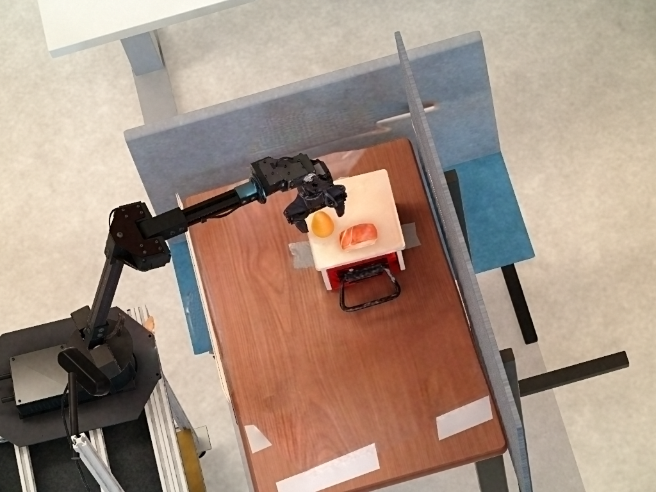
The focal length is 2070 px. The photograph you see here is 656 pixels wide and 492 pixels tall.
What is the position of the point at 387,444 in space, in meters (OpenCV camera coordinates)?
(0.091, 0.306, 3.181)

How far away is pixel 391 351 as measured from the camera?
3247mm

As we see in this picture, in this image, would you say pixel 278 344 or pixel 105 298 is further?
pixel 278 344

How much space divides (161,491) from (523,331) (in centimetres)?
96.1

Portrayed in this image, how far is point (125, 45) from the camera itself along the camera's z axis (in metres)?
4.141

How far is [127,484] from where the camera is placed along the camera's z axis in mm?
3236

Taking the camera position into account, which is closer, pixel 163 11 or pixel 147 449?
pixel 147 449

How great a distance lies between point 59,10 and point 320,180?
699mm

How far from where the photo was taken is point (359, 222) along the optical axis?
3241mm

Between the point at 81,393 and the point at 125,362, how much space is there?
0.094 m

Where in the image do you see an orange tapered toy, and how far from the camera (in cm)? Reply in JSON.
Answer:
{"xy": [321, 221], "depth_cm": 320.6}

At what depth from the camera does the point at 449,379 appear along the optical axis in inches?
126.53

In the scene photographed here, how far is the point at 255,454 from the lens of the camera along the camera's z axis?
10.509ft

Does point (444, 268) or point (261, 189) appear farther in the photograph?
point (444, 268)

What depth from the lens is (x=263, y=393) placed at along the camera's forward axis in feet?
10.646

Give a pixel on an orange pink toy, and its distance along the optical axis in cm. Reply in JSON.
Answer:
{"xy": [363, 232], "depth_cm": 320.2}

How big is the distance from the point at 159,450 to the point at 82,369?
1.200ft

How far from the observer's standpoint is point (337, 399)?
322.4 centimetres

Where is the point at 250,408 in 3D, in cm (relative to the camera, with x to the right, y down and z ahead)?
(-12.1, 25.4, 323.7)
